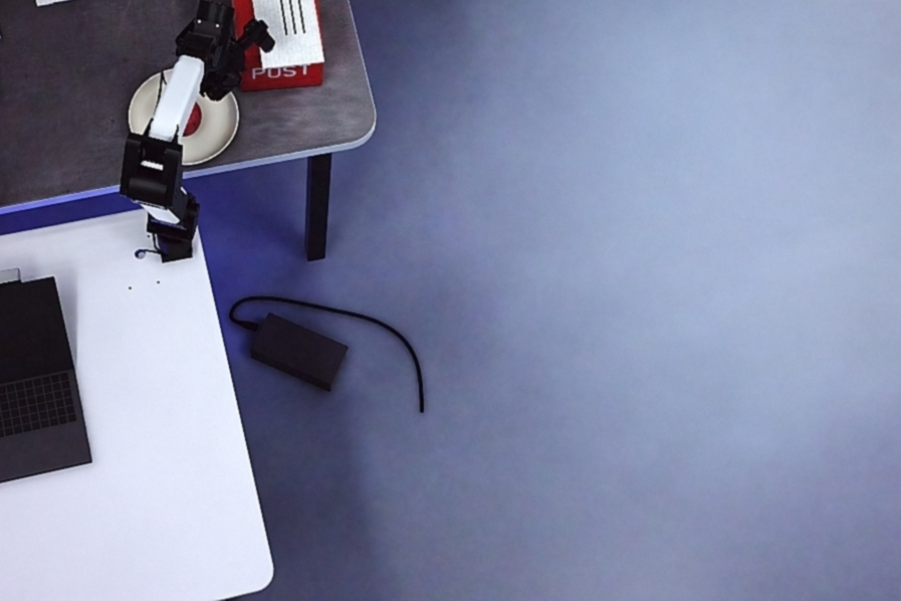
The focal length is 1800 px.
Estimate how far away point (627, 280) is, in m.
4.10
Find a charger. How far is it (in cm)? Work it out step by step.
Pixel: (320, 363)
Edge pixels: (258, 334), (340, 369)
Span in the image = √((340 - 258)² + (369 - 334)²) = 89 px
True span ≈ 19.4 cm
Depth = focal length · true span / span in the image = 1800 · 19.4 / 89 = 392.4 cm
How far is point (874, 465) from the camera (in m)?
3.99
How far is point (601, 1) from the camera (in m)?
4.38
